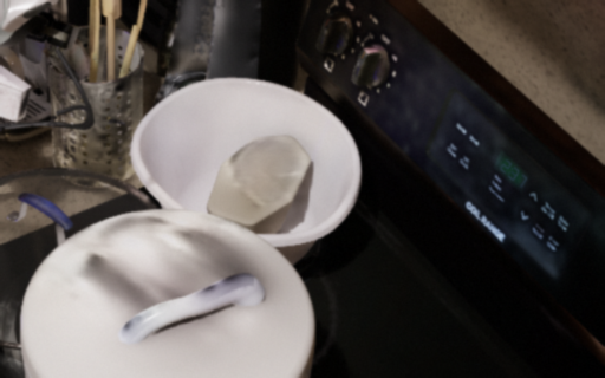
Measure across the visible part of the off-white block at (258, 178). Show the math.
Physical span ≈ 10.0 cm
Endpoints: (223, 162), (295, 195)
Apparent span = √((295 − 223)² + (195 − 162)²) = 79 px
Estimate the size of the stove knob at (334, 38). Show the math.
Physical span ≈ 5.1 cm
Endpoints: (334, 11), (334, 53)
Apparent span = 53 − 11 = 42 px
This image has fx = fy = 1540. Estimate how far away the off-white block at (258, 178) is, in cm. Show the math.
Distance = focal length × physical span ÷ apparent span = 1540 × 10.0 ÷ 79 = 194.9 cm
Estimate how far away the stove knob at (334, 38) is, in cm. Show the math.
Distance = focal length × physical span ÷ apparent span = 1540 × 5.1 ÷ 42 = 187.0 cm
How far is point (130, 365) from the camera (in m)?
1.438
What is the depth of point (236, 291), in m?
1.479
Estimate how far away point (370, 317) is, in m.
1.839
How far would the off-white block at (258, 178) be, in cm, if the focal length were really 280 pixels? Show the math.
Distance = focal length × physical span ÷ apparent span = 280 × 10.0 ÷ 79 = 35.4 cm
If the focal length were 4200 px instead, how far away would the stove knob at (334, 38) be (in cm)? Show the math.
Distance = focal length × physical span ÷ apparent span = 4200 × 5.1 ÷ 42 = 510.0 cm
